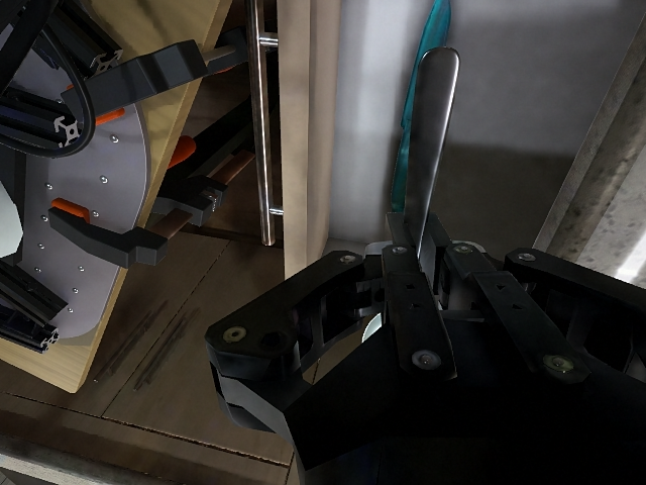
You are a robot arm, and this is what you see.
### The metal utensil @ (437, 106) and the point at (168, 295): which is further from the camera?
point at (168, 295)

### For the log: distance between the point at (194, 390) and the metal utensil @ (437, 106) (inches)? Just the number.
33.3

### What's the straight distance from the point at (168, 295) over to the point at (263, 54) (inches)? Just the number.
36.6

